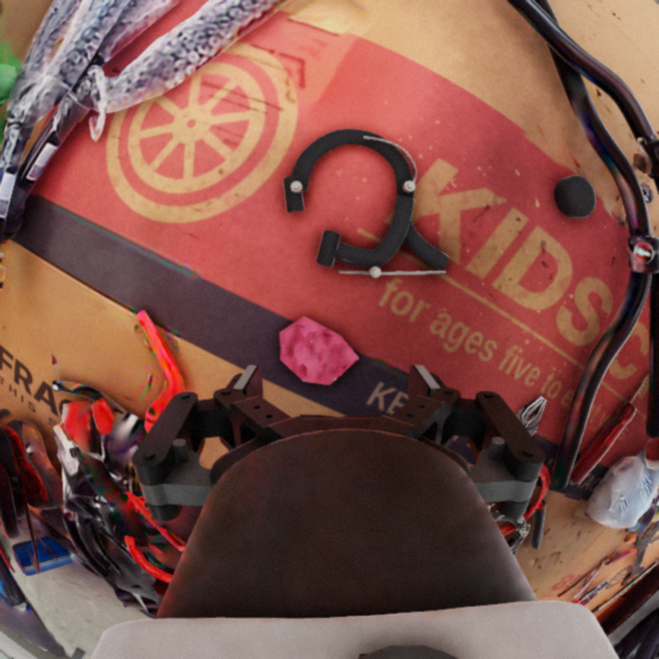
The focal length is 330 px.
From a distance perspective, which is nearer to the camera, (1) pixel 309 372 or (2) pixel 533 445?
(2) pixel 533 445

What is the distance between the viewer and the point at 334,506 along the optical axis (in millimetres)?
45

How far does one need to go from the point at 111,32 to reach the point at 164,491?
34.7cm

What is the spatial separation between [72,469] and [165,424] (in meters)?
0.263

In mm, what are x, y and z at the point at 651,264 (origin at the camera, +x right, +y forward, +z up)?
(255, 174, 52)

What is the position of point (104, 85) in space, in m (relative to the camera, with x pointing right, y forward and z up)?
(-0.180, 0.173, 0.195)

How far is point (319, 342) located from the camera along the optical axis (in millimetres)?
247

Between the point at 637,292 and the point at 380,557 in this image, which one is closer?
the point at 380,557

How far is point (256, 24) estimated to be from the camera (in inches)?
7.22

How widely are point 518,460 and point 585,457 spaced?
311 mm

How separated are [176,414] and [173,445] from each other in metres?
0.023

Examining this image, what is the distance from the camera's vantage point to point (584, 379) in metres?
0.235

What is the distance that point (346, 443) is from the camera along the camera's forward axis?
0.203 ft

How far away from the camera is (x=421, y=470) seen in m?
0.056

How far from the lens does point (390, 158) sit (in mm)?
219

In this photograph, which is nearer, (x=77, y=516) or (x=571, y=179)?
(x=571, y=179)

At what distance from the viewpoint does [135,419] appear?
267 mm

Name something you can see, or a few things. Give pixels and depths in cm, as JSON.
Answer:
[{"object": "pink scrap", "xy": [325, 351], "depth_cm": 24.9}, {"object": "black handlebar", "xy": [615, 163], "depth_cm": 17.5}, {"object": "black brake caliper", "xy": [358, 137], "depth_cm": 21.4}, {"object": "white plastic bag", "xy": [627, 485], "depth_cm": 25.8}]
